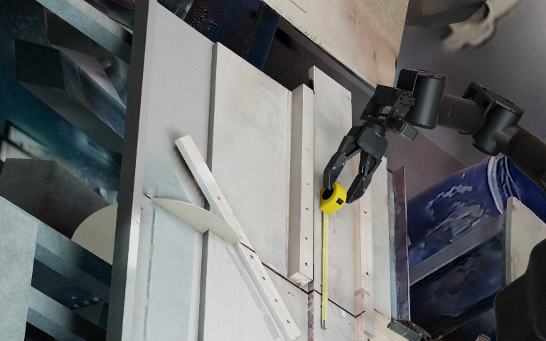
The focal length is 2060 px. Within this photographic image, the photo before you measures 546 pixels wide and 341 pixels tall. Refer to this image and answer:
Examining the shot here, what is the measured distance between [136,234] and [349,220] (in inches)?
28.83

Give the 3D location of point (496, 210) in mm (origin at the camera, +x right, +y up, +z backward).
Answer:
(615, -110, -5658)

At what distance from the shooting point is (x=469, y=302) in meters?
5.799

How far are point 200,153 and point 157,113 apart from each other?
0.417 ft

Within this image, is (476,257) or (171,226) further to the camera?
(476,257)

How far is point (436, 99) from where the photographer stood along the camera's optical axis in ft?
14.914

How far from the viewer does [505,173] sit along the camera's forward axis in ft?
19.490

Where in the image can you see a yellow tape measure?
(332, 202)

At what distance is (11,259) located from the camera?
152.57 inches

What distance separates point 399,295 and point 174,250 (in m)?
0.720

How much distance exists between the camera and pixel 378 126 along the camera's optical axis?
4486 mm

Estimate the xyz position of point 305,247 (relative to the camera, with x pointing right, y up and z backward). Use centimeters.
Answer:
(6.8, -16.2, -432.2)

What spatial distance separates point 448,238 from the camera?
573.4 centimetres

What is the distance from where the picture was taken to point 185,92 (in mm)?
4374

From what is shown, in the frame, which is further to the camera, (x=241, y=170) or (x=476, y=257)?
(x=476, y=257)

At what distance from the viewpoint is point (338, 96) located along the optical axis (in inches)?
187.75

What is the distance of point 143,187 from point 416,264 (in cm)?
183.2

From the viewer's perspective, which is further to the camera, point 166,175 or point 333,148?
point 333,148
